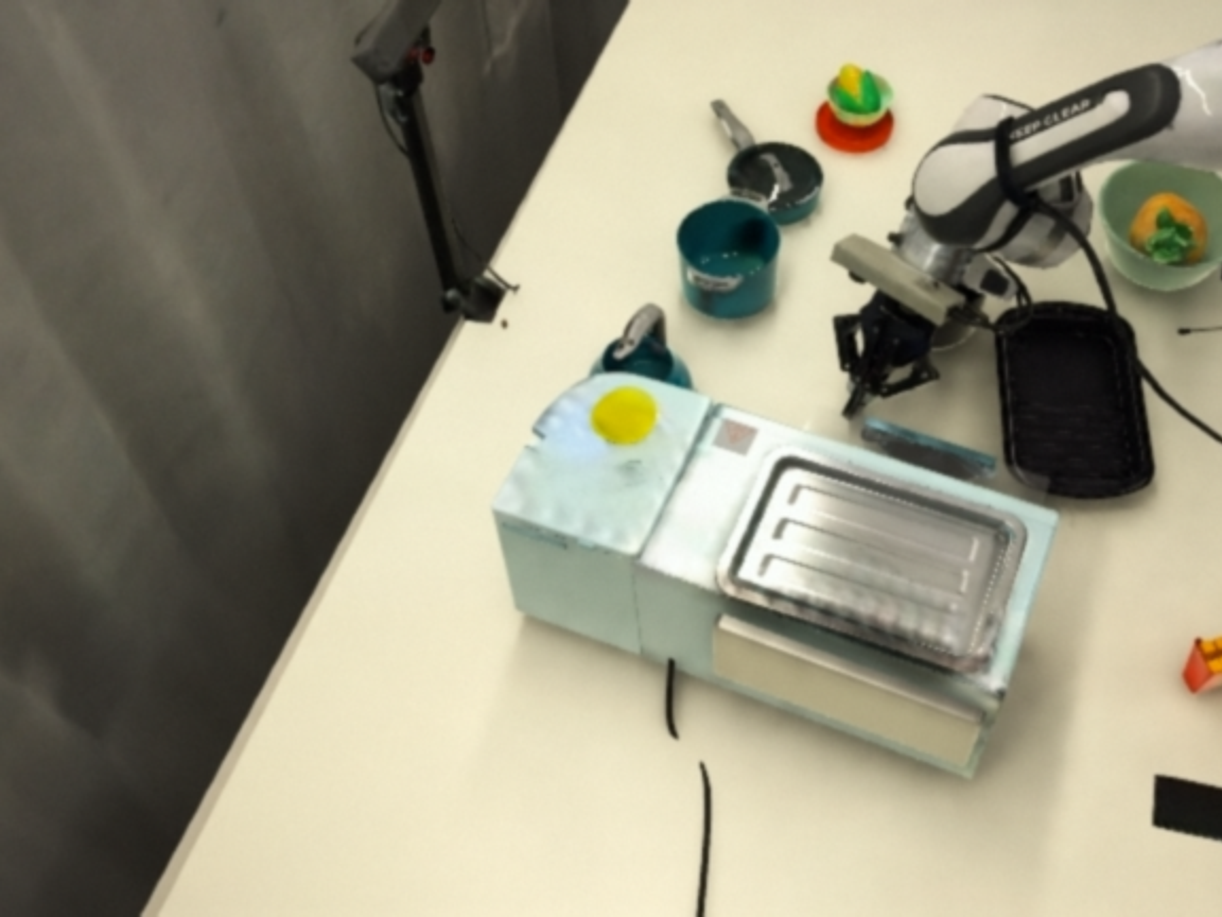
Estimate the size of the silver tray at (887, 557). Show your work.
True size ≈ 23.0 cm
Opposite edges: (740, 512), (1007, 599)
Size in the image = √((1007 − 740)² + (599 − 512)²) = 281 px
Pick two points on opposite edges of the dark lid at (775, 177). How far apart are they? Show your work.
True size ≈ 11.3 cm
Opposite edges: (727, 177), (823, 177)
Size in the image = 823 − 727 = 96 px
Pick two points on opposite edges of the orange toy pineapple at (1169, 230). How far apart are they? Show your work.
True size ≈ 8.3 cm
Opposite edges: (1137, 214), (1205, 248)
Size in the image = √((1205 − 1137)² + (248 − 214)²) = 76 px
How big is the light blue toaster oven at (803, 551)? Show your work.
True size ≈ 44.8 cm
Opposite edges: (524, 447), (1024, 633)
Size in the image = √((1024 − 524)² + (633 − 447)²) = 533 px
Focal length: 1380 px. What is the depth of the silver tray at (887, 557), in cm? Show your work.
Depth = focal length × true size / size in the image = 1380 × 23.0 / 281 = 113.0 cm
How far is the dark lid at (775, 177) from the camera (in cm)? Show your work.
Depth = focal length × true size / size in the image = 1380 × 11.3 / 96 = 162.4 cm
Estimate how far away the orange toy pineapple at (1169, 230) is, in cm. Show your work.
Depth = focal length × true size / size in the image = 1380 × 8.3 / 76 = 150.7 cm
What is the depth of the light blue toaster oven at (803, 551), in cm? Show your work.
Depth = focal length × true size / size in the image = 1380 × 44.8 / 533 = 116.0 cm
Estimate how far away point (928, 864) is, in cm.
120.5
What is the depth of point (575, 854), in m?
1.20
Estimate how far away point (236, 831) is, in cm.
121.0
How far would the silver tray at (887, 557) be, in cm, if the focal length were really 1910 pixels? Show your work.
Depth = focal length × true size / size in the image = 1910 × 23.0 / 281 = 156.3 cm
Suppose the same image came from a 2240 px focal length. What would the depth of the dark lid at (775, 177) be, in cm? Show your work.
Depth = focal length × true size / size in the image = 2240 × 11.3 / 96 = 263.7 cm
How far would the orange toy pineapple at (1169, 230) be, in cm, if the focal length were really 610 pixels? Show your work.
Depth = focal length × true size / size in the image = 610 × 8.3 / 76 = 66.6 cm
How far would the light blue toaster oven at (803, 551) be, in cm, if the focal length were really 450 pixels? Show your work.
Depth = focal length × true size / size in the image = 450 × 44.8 / 533 = 37.8 cm
